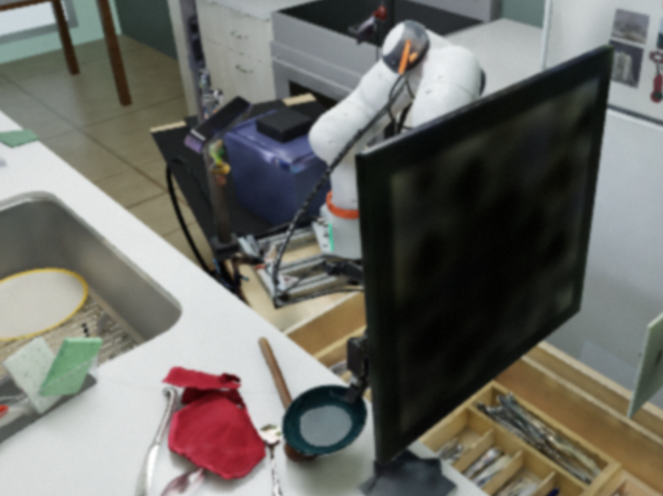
How far away does the green sponge at (64, 361) sit from the point where this was shot (centimetres)? Number only. 118.9
Width of the dark teal small dish at (344, 420) please. Give it in centimetres. Number only. 13.0
